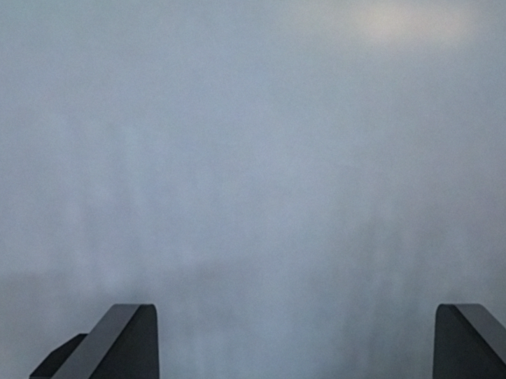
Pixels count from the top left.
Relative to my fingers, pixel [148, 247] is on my left.
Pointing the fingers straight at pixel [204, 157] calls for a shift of 2.5 centimeters left and 3.1 centimeters up.
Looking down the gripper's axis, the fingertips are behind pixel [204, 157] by 4.1 centimeters.
